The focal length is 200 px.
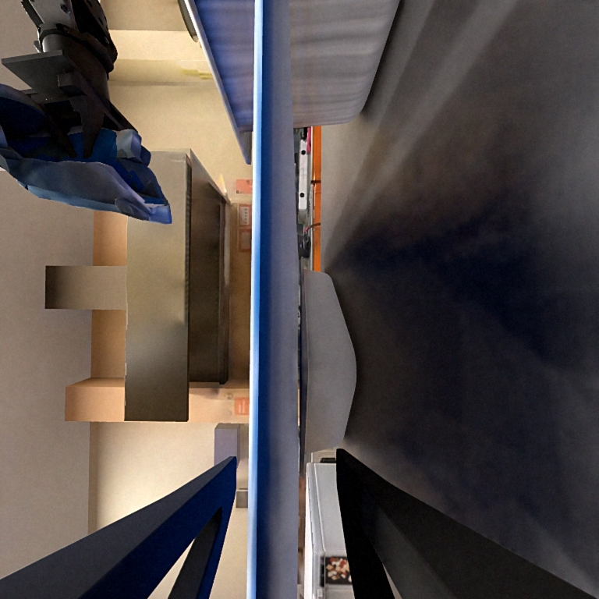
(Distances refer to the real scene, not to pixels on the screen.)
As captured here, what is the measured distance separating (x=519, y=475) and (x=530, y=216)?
8.9 cm

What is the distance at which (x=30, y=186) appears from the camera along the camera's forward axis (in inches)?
8.92

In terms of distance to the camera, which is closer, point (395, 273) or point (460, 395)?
point (460, 395)

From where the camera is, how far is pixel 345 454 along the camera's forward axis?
71 mm

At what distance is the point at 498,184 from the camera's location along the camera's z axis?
0.256ft

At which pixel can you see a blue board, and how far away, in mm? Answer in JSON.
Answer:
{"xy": [268, 349], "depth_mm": 37}

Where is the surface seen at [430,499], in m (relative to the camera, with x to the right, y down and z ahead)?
(0.076, 0.115, 0.116)

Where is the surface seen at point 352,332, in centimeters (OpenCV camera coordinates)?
(7.6, 4.7, 28.6)

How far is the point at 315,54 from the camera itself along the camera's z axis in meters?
0.175

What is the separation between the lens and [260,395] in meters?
0.035

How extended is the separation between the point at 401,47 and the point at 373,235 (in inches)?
5.44

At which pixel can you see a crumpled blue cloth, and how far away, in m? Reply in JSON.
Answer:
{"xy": [120, 173], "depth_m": 0.249}

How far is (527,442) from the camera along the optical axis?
0.068 metres

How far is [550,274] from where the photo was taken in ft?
0.203

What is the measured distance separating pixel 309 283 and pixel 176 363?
5.670 feet

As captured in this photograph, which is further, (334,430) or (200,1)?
(334,430)

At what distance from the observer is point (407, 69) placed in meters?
0.146

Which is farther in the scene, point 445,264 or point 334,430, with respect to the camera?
point 334,430

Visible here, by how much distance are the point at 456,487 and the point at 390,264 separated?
14.1 centimetres
